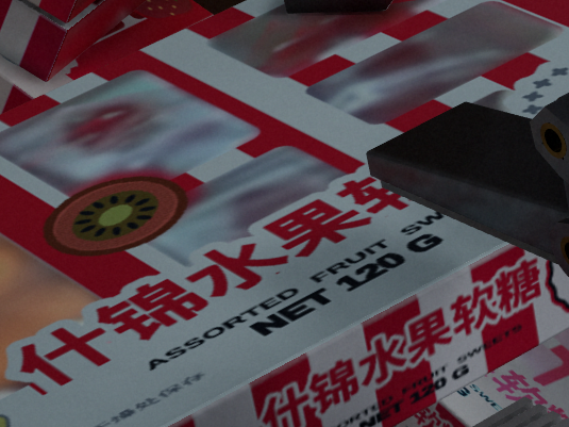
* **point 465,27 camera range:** 588 millimetres
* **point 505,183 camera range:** 468 millimetres
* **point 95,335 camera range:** 506 millimetres
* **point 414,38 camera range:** 588 millimetres
